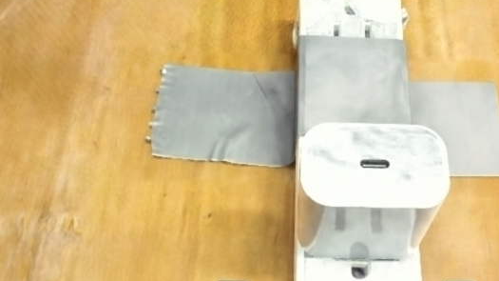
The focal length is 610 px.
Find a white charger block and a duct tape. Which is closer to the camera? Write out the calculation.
White charger block: pixel (350, 194), depth ≈ 16.9 cm
Duct tape: pixel (282, 104), depth ≈ 26.0 cm
Compare the depths: 16.9 < 26.0
Closer to the camera: white charger block
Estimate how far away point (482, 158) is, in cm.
25.6
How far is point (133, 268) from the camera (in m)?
0.231
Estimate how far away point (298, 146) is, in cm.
22.6
